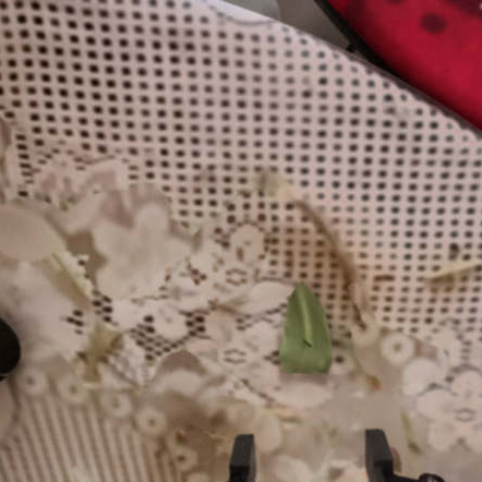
Let me know the depth of the small pointed leaf. -> 238 millimeters
is the small pointed leaf over 10 millimeters wide
True or false? -> True
